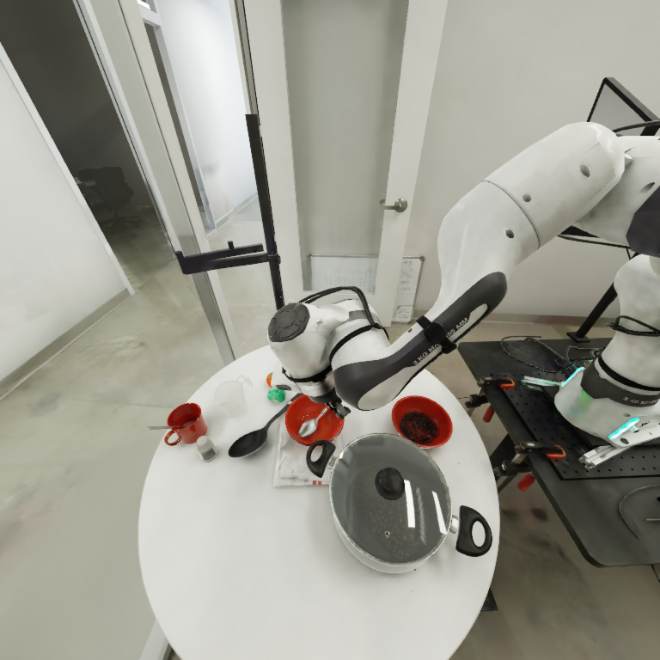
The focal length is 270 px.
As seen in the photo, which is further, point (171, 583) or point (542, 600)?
point (542, 600)

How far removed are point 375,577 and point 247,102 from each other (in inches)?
80.76

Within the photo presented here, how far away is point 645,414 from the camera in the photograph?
1.863ft

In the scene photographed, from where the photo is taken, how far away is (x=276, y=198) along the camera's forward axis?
5.674 ft

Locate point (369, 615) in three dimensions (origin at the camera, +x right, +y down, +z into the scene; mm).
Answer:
(72, 523, 486)

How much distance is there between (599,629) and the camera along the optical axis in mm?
957

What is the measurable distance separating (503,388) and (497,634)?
3.095 ft

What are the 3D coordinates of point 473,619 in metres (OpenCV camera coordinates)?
(0.259, 0.524, 0.482)

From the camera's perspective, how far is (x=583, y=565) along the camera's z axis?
109.2 cm

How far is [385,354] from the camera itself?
1.125 ft

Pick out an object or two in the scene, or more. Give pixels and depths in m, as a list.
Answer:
- clear measuring cup (227, 396): 0.836 m
- red mug (177, 414): 0.752 m
- cookware (404, 516): 0.498 m
- red bowl (447, 428): 0.731 m
- black serving spoon (249, 442): 0.743 m
- pot (463, 547): 0.480 m

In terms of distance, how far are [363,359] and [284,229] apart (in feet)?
5.61

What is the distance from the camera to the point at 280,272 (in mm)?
2062

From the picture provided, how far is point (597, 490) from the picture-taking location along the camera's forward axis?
1.857 feet

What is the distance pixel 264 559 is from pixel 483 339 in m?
2.21

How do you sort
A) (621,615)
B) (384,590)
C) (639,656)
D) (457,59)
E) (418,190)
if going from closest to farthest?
(384,590) → (639,656) → (621,615) → (457,59) → (418,190)

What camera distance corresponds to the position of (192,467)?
695mm

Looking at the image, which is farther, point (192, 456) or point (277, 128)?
point (277, 128)
